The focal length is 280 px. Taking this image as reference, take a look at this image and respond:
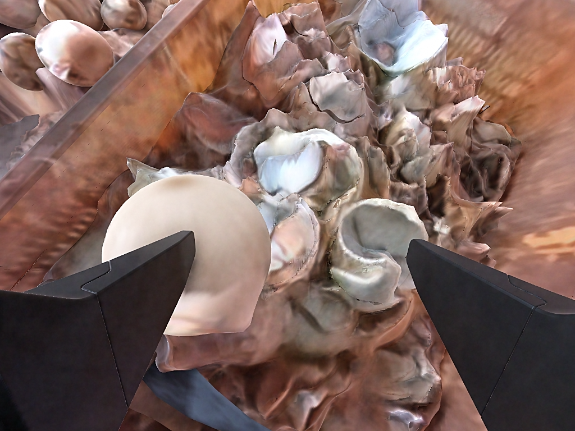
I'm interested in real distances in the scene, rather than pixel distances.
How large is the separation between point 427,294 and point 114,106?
233mm

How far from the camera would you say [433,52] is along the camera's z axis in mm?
289

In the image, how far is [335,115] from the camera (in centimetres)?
25.8

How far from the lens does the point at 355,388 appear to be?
24.4 cm

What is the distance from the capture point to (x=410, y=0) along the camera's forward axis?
30.2cm

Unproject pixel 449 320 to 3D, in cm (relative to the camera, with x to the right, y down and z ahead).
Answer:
(5.0, 3.3, 8.8)

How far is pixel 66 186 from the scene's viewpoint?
20.9 centimetres

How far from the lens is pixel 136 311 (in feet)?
0.24

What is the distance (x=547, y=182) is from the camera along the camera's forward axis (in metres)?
0.28

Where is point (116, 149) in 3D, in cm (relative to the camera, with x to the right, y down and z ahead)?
(-14.1, -5.4, 23.4)

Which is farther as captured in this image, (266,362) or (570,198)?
(570,198)

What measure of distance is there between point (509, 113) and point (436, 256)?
1.318 feet

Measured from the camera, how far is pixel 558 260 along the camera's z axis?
0.706 feet

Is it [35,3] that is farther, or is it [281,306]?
[35,3]

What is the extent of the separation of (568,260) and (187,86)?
0.34 metres

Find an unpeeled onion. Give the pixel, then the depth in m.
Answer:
(73, 53), 0.400 m

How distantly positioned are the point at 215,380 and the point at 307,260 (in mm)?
133
